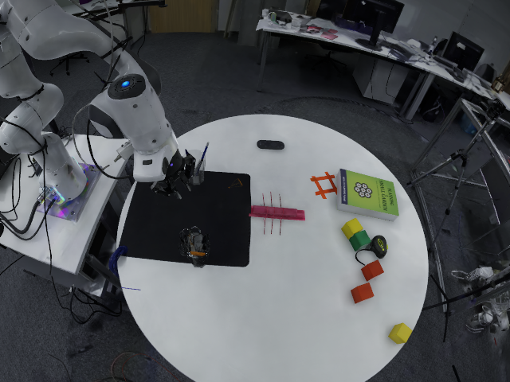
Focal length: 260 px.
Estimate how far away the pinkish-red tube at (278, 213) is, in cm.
93.4
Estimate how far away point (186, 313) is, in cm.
67.5
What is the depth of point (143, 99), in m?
0.38
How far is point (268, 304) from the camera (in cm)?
72.1
